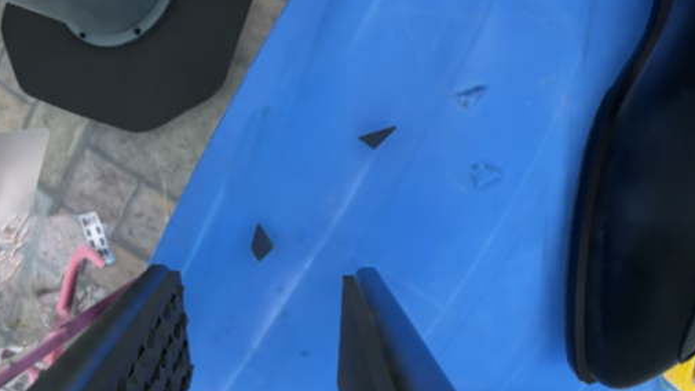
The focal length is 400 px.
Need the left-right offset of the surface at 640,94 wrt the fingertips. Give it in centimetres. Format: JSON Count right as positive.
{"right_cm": 12.7}
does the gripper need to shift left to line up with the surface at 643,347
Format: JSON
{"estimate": false}
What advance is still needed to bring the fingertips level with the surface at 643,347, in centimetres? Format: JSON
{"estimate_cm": 1.1}
